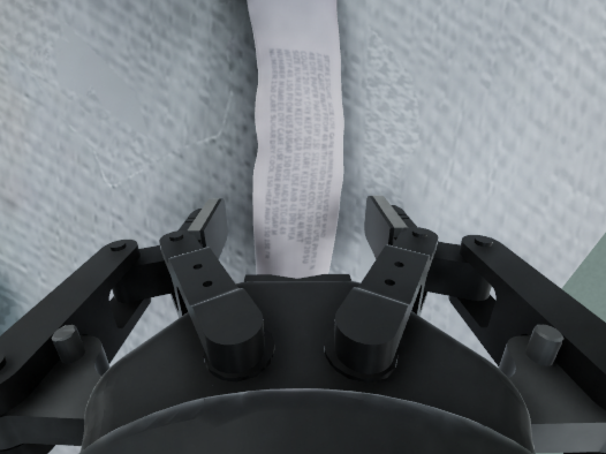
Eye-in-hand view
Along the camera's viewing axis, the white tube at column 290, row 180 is 5.5 inches out.
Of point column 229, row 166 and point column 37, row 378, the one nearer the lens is point column 37, row 378.
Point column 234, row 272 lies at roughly 7.0 inches from the camera.
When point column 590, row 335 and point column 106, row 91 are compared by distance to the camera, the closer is point column 590, row 335.
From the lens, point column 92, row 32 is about 5.8 inches away.
